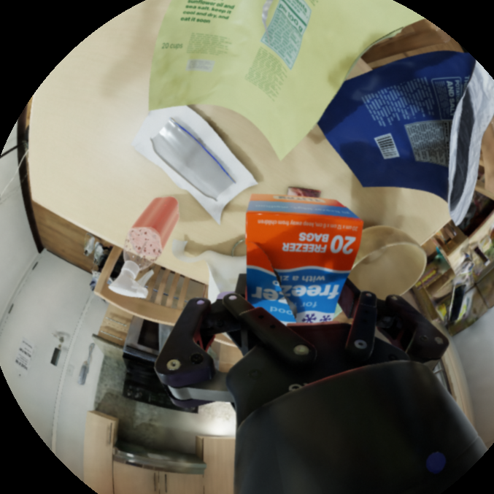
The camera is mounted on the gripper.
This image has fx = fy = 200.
Query: What's the left-right and up-down distance between where the gripper is pointing and the dark blue snack bag at pixel column 437, row 134 in cm? Format: JSON Use signs: + is right and up.
Result: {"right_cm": 20.0, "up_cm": 17.5}
Query: Does the spray bottle at pixel column 136, row 249 sit on the left-hand side of the gripper in this picture? Format: JSON
Result: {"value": true}
Query: Along the hand's own axes, what displacement gets it to the zip bag at pixel column 207, row 174 in cm? Format: JSON Use signs: + is right and up and forward.
Result: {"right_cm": -13.7, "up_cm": 11.6, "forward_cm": 26.5}
Query: Give the horizontal offset in the image from the fingertips to the spot at pixel column 406, row 184. (Unit: cm) Format: JSON Use signs: + is right.
Result: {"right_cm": 22.7}
Query: How far must the end effector move forward until its tips are level with the dark blue snack bag at pixel column 437, row 134 in cm? Format: JSON
Result: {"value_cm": 3.6}
Query: Work out how much the end effector should move sideways and vertically to point at the spot at pixel column 236, row 220. (Unit: cm) Format: JSON Use signs: + is right and up.
Result: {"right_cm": -8.5, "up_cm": 0.6}
Query: How far is the spray bottle at pixel column 136, row 249 from where the picture was taken in cm? Format: JSON
Result: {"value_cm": 29.6}
